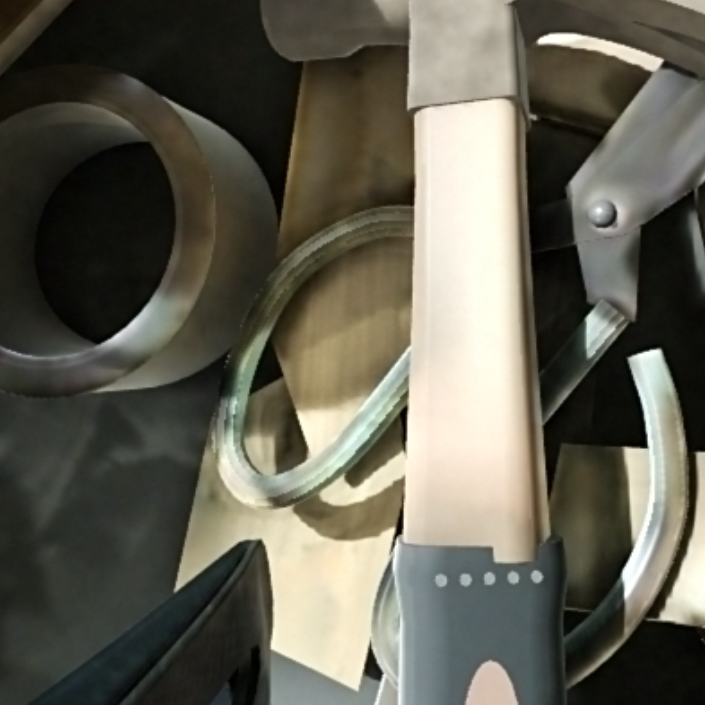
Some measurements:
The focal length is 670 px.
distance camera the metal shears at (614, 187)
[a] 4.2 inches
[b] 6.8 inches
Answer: b
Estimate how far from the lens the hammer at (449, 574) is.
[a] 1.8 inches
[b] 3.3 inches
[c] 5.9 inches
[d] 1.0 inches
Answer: c
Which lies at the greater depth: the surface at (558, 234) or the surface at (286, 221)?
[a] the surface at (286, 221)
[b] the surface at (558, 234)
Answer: a
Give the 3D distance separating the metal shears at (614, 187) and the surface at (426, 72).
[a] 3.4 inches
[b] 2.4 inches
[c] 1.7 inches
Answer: b
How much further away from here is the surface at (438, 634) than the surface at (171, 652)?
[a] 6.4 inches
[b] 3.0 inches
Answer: b
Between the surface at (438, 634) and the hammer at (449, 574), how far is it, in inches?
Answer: 0.4 inches.
